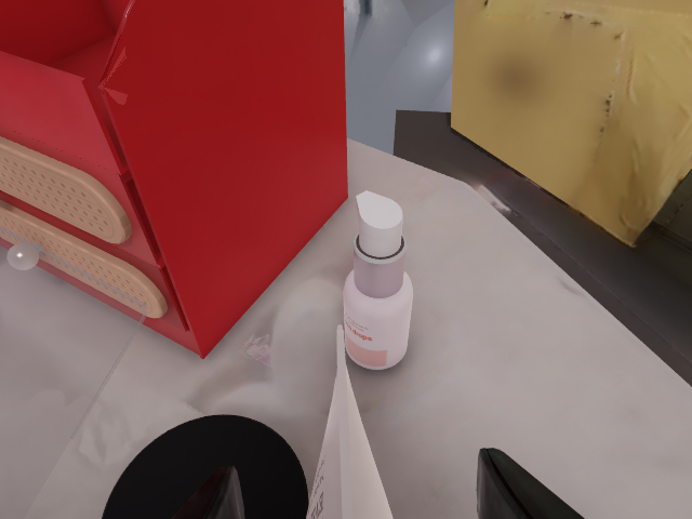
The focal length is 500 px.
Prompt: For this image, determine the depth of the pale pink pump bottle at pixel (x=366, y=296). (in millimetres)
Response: It's roughly 253 millimetres from the lens.

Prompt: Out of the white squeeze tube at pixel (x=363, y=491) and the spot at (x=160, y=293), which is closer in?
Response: The white squeeze tube at pixel (x=363, y=491), it seems.

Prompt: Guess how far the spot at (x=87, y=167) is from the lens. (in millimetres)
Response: The depth is 213 millimetres.

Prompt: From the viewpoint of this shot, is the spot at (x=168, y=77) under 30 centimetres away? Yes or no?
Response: yes

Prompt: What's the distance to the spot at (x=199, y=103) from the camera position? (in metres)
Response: 0.223 metres or so.

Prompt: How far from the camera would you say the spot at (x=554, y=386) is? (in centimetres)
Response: The spot at (x=554, y=386) sits about 28.3 centimetres away.

